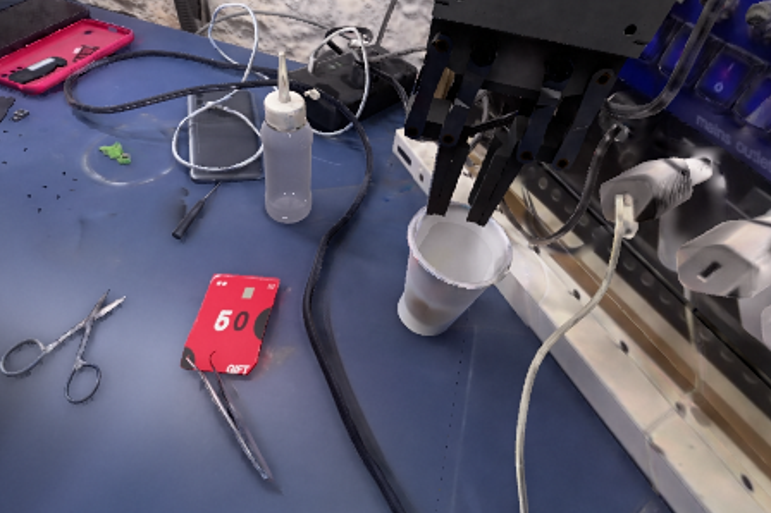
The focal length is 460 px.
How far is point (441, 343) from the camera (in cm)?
36.6
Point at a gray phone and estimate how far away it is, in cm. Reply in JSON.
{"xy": [207, 143], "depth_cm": 47.9}
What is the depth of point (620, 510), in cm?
30.0
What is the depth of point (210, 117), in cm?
50.9
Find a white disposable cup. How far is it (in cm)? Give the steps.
Position in the image: (443, 291)
Edge pixels: (408, 264), (504, 277)
Apparent size = sqrt((504 - 408)**2 + (277 - 264)**2) = 97 px
Real size ~ 6.6 cm
Depth = focal length * real size / apparent size = 460 * 6.6 / 97 = 31.3 cm
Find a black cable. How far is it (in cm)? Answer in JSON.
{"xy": [341, 401], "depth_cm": 31.8}
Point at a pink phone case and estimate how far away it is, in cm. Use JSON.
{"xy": [71, 33], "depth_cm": 59.4}
